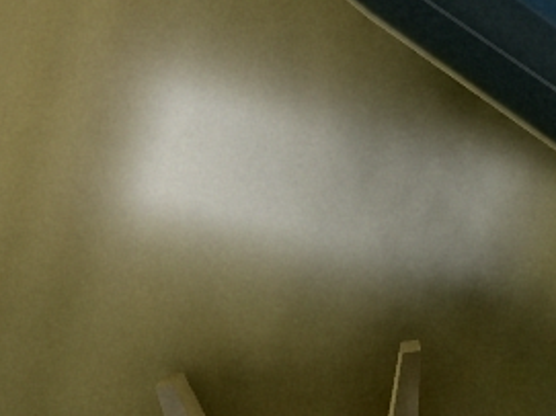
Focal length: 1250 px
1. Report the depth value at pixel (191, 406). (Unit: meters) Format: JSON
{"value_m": 0.146}
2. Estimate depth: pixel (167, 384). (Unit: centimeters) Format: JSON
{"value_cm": 14.4}
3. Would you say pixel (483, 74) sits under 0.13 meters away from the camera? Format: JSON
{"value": true}
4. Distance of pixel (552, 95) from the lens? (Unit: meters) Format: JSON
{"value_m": 0.074}
